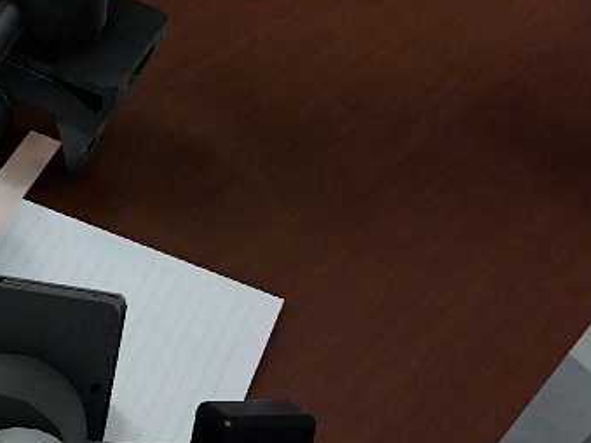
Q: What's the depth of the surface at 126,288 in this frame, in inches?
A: 19.8
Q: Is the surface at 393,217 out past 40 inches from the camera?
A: No.
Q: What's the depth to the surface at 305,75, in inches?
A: 25.1
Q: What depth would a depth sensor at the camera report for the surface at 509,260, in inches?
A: 22.7
